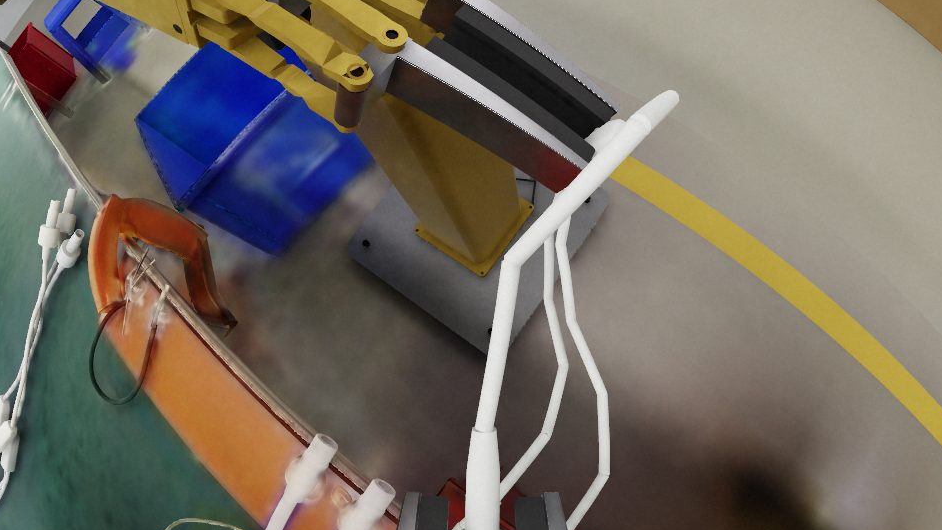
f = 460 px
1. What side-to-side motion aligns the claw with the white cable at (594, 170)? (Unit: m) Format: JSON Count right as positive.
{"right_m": 0.020}
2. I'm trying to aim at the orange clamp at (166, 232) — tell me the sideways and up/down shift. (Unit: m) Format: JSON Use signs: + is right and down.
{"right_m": -0.241, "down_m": -0.028}
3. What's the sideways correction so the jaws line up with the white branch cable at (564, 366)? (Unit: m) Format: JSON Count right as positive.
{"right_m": 0.040}
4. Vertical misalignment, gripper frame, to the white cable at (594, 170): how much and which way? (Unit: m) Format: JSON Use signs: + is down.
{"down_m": -0.093}
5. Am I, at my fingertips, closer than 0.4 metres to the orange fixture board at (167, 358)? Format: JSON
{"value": true}
